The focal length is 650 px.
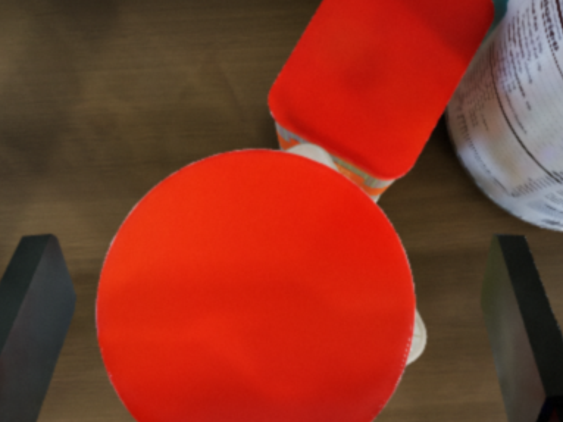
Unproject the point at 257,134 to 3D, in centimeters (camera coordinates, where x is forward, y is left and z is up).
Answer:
(26.4, 0.9, 3.1)

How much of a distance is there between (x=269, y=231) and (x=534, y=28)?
0.095 meters

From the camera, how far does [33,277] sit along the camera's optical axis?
12.1 centimetres

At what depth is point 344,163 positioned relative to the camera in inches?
7.64

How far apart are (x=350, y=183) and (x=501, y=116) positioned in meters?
0.106

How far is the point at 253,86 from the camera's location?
26.6cm

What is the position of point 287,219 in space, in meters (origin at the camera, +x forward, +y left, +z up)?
(0.112, -0.001, -0.001)

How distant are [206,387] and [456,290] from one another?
0.545 ft

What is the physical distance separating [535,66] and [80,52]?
7.25 inches

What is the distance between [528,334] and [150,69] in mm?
201

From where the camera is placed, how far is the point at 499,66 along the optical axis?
7.49 inches

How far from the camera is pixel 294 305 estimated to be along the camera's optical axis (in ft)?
0.363

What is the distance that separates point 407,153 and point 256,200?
81 millimetres

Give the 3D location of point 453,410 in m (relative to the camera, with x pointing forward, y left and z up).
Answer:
(0.251, -0.066, -0.076)

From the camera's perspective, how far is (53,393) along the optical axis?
0.843ft

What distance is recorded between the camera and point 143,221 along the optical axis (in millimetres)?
113

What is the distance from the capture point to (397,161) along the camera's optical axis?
0.182 m

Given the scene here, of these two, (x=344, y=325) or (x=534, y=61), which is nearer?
(x=344, y=325)

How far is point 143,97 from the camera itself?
267 mm
